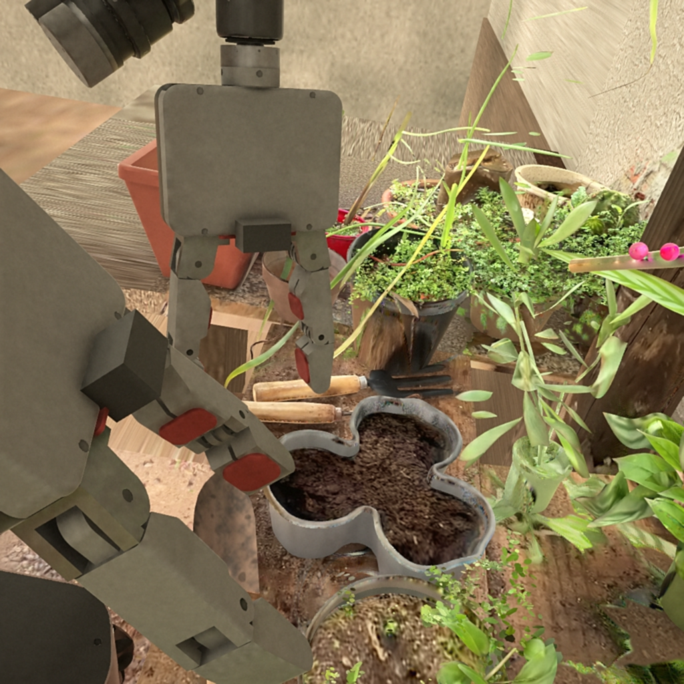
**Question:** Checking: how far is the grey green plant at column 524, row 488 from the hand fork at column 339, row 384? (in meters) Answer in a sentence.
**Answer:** The distance is about 0.230 metres.

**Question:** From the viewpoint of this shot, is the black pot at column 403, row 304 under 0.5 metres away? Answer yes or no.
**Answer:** no

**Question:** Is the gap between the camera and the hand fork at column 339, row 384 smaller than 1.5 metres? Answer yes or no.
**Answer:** yes

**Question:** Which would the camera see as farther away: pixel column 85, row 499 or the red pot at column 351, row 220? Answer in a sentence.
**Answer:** That would be the red pot at column 351, row 220.

